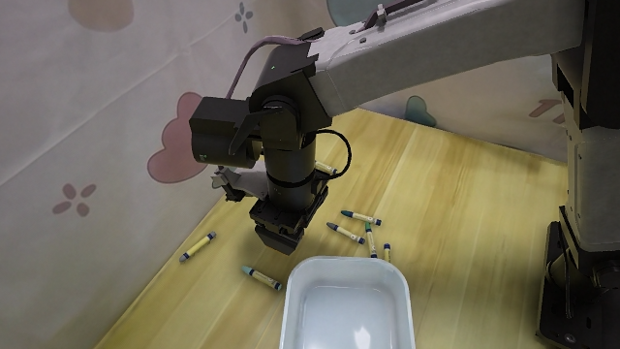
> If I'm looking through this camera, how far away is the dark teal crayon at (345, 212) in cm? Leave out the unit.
60.7
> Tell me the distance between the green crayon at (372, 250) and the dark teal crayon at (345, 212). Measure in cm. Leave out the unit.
8.6
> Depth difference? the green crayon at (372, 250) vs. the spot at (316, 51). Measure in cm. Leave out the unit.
27.9
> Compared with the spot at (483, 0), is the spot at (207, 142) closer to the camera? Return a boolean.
False
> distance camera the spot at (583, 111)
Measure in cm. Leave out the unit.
25.5
